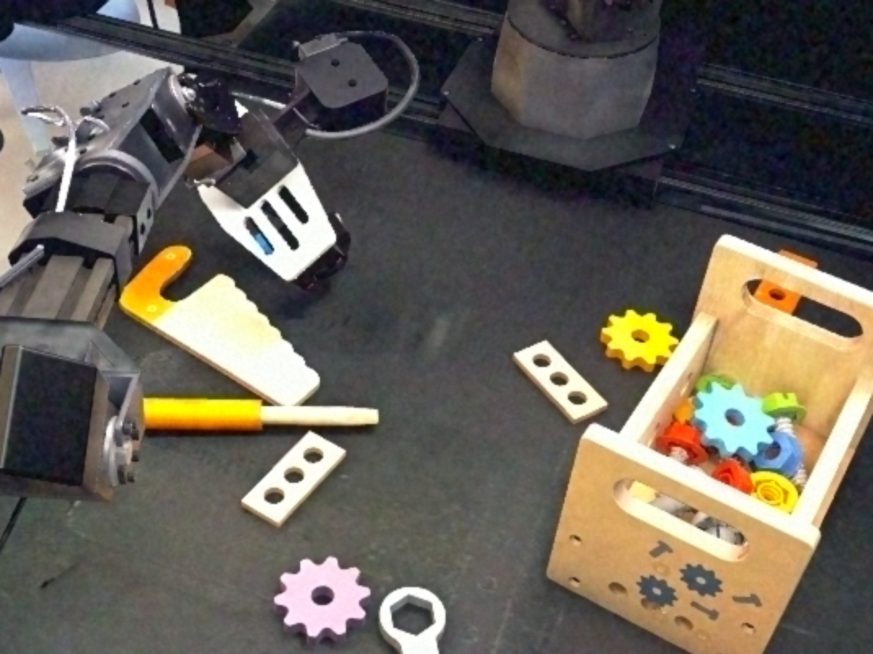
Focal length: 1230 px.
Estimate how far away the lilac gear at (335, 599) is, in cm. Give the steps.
Real size ≈ 5.4 cm
Opposite edges: (274, 604), (370, 597)
Apparent size = √((370 - 274)² + (604 - 597)²) = 96 px
Depth = focal length × real size / apparent size = 1230 × 5.4 / 96 = 69.2 cm
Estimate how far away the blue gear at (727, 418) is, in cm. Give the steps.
Real size ≈ 5.3 cm
Opposite edges: (695, 397), (768, 446)
Apparent size = √((768 - 695)² + (446 - 397)²) = 88 px
Depth = focal length × real size / apparent size = 1230 × 5.3 / 88 = 74.1 cm
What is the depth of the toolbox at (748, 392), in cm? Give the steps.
Real size ≈ 23.9 cm
Opposite edges: (633, 622), (811, 267)
Apparent size = √((811 - 633)² + (622 - 267)²) = 397 px
Depth = focal length × real size / apparent size = 1230 × 23.9 / 397 = 74.0 cm
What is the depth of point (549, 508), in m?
0.767
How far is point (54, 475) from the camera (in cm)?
38.5
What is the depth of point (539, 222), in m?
0.968
